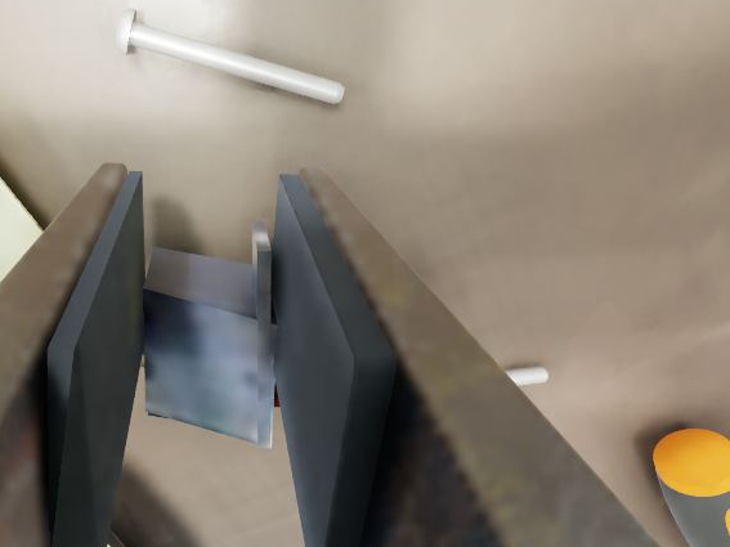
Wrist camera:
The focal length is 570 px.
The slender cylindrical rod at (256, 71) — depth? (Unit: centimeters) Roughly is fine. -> That's 10 cm.
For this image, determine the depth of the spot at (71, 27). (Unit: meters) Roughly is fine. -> It's roughly 0.09 m from the lens.
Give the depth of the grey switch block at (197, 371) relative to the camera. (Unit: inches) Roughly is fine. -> 3 in or so.
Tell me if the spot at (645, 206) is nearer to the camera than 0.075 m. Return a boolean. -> false
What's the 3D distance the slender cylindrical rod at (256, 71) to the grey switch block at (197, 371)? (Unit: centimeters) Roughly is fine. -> Just about 5 cm.
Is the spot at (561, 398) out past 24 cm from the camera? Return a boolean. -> false
